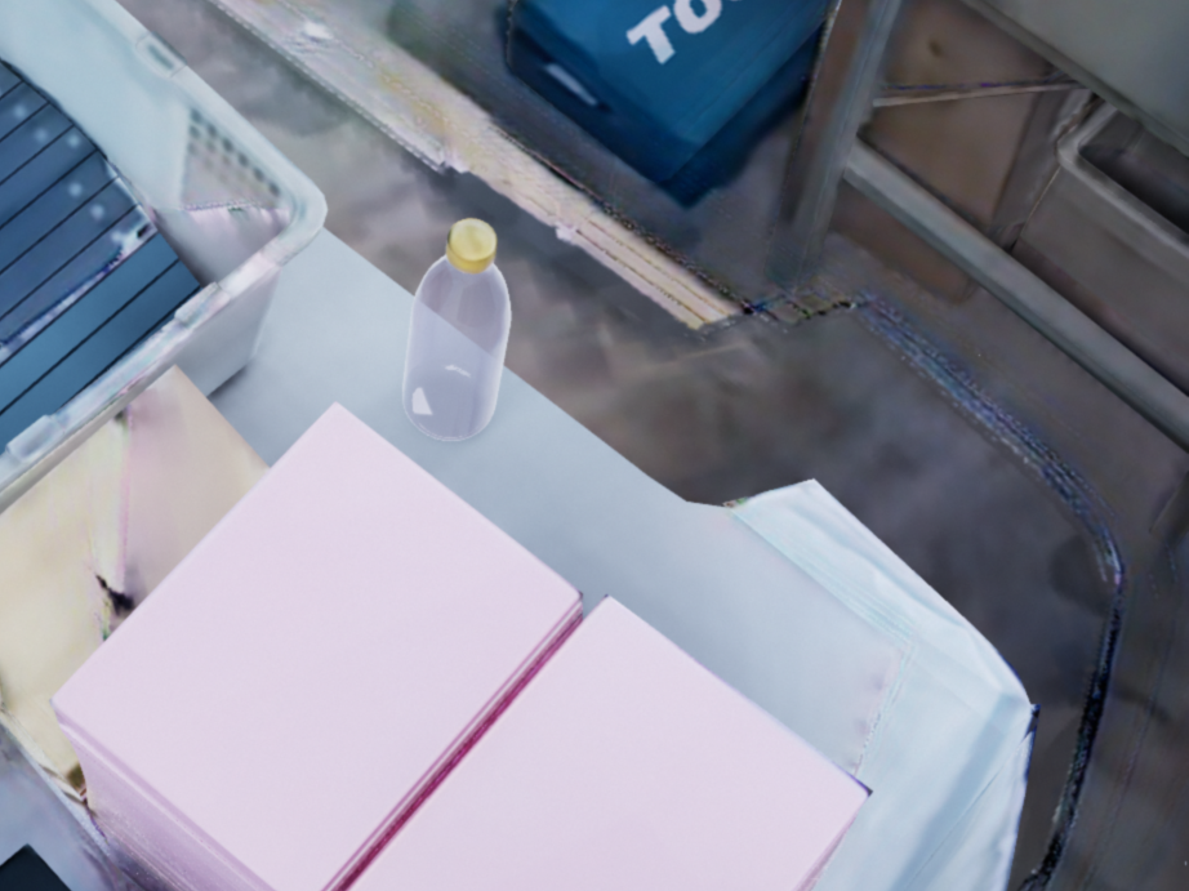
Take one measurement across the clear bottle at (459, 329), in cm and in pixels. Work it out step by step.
Actual span ≈ 6.1 cm
Opposite edges: (410, 323), (507, 335)
Span in the image = √((507 - 410)² + (335 - 323)²) = 98 px
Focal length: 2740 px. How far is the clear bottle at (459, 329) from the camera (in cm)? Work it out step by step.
Depth = focal length · actual span / span in the image = 2740 · 6.1 / 98 = 170.6 cm
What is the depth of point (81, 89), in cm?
178.5
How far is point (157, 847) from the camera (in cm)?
138.5
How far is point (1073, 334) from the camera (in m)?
2.522
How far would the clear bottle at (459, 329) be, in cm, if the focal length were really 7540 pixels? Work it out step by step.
Depth = focal length · actual span / span in the image = 7540 · 6.1 / 98 = 469.3 cm
